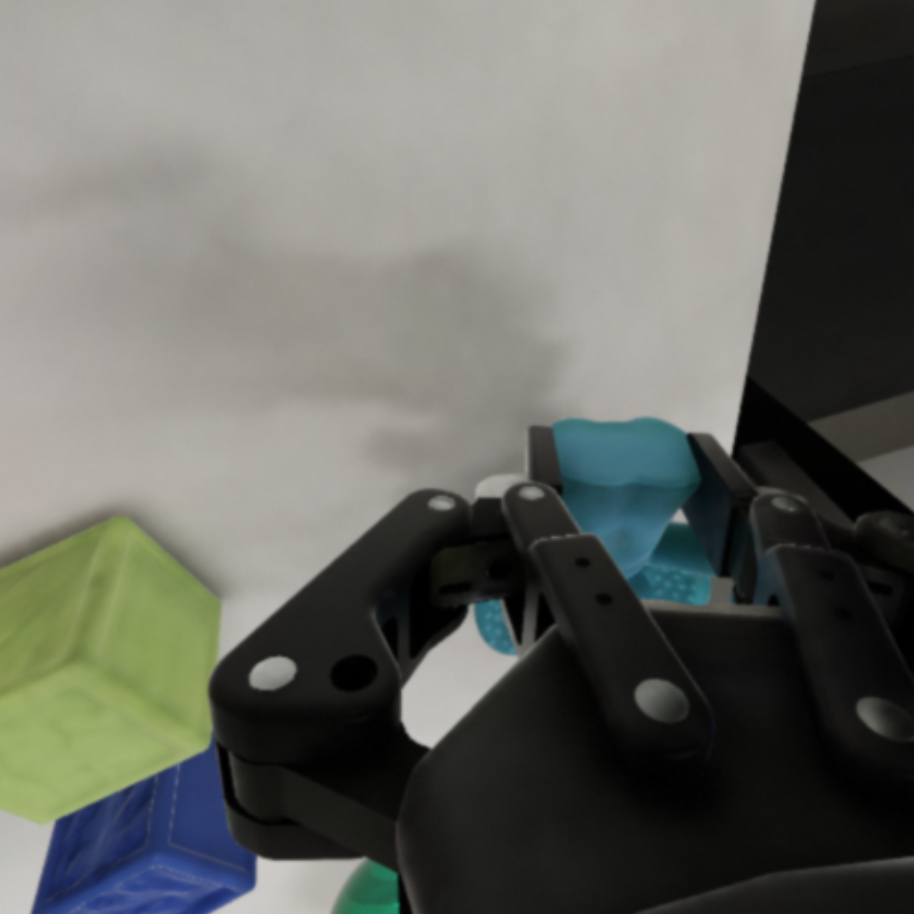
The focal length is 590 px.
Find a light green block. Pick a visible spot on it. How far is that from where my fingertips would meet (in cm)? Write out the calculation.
Where the fingertips would meet: pixel (614, 458), depth ≈ 16.8 cm
Light green block: pixel (86, 698), depth ≈ 15.1 cm
Ahead = object depth - fingertip depth = 15.1 - 16.8 = -1.7 cm
Right of the fingertips ≈ -13.8 cm
Down from the fingertips ≈ 6.0 cm
Total distance = sqrt(ahead^2 + right^2 + down^2) = sqrt((-1.7)^2 + (-13.8)^2 + 6.0^2) = 15.1 cm
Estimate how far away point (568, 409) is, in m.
0.215
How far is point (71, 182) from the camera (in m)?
0.136
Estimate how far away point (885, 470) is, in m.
1.329
